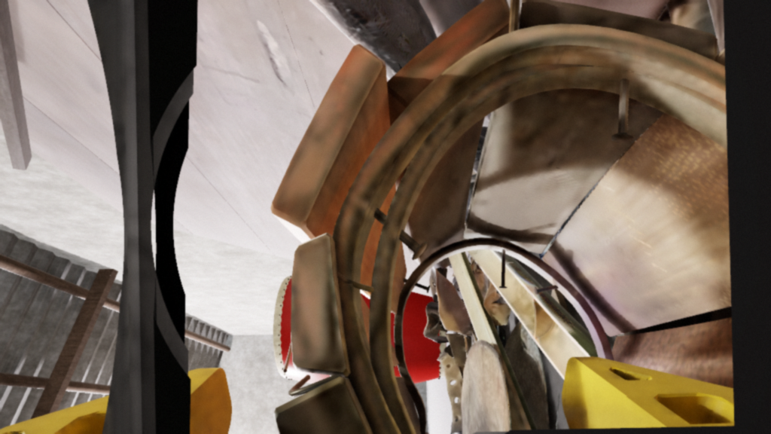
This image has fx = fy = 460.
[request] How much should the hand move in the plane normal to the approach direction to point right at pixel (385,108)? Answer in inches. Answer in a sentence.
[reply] Aligning the claw with pixel (385,108) in the gripper's own frame takes 0.1 in left and 2.1 in up.
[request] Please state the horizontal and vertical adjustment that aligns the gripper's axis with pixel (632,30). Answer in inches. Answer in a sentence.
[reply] Aligning the claw with pixel (632,30) in gripper coordinates takes 2.3 in right and 2.8 in up.
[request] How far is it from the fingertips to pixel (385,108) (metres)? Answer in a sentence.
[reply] The separation between the fingertips and pixel (385,108) measures 0.065 m.
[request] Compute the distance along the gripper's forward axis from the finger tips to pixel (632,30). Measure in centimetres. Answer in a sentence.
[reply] Measured along the approach axis, the fingertips are short of pixel (632,30) by 4.4 cm.
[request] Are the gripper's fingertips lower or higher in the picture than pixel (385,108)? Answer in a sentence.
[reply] The gripper's fingertips are lower in the picture.
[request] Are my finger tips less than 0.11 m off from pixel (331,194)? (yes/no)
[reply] yes
